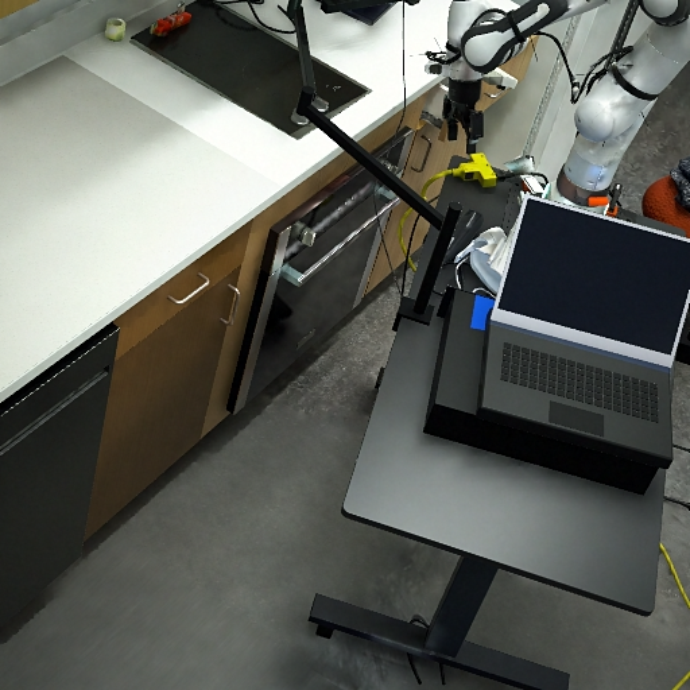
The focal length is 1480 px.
depth of the yellow power splitter at pixel (485, 175)
Answer:
11.4 feet
depth of the black box at pixel (458, 333)
Answer:
9.8 feet
depth of the laptop at pixel (565, 355)
Answer:
9.7 feet
depth of the oven door at pixel (279, 307)
Answer:
11.4 feet
depth of the spot at (214, 465)
Answer:
12.1 feet
